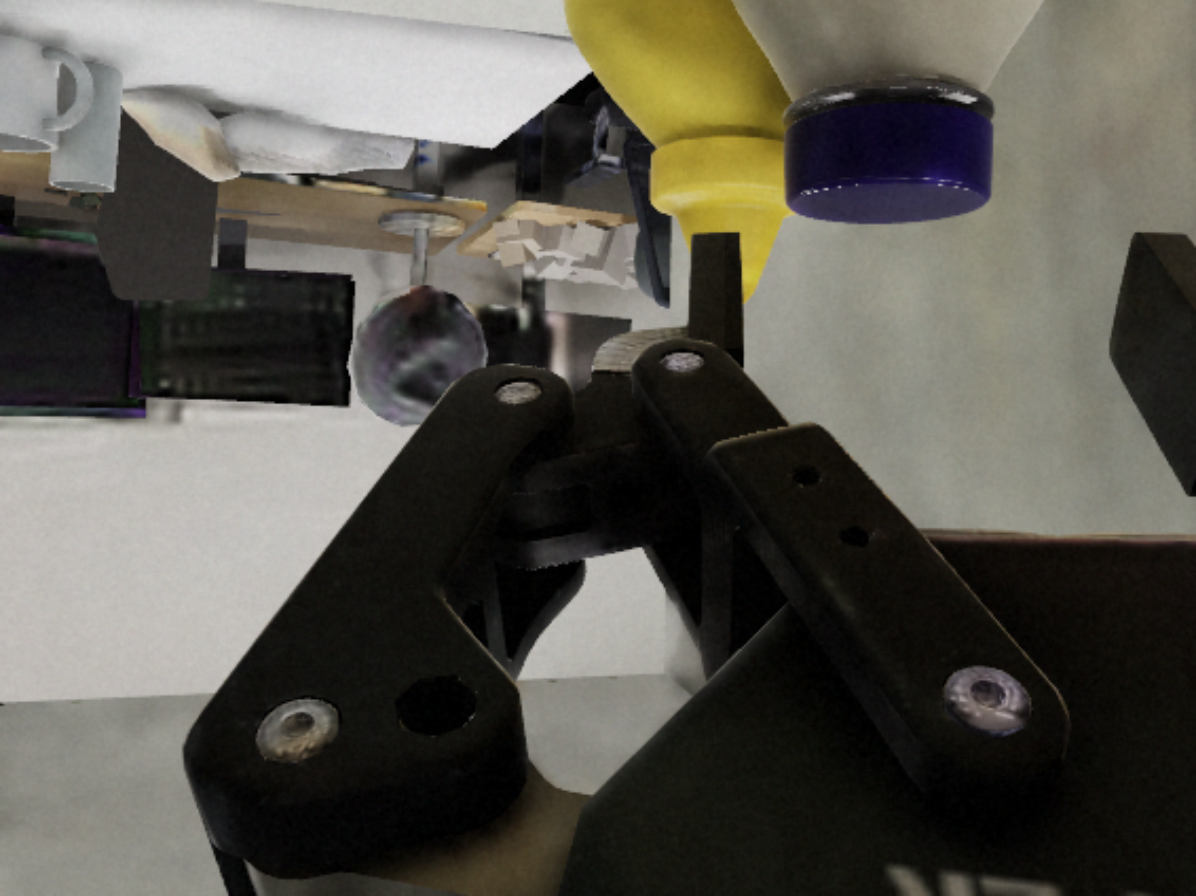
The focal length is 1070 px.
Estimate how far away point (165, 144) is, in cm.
95.7
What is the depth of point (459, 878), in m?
0.077
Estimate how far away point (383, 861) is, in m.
0.078
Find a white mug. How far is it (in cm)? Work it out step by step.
Location: (17, 81)
Edge pixels: (46, 46), (46, 151)
Size in the image = 151 − 46 = 105 px
True size ≈ 8.3 cm
Depth = focal length × true size ÷ size in the image = 1070 × 8.3 ÷ 105 = 84.6 cm
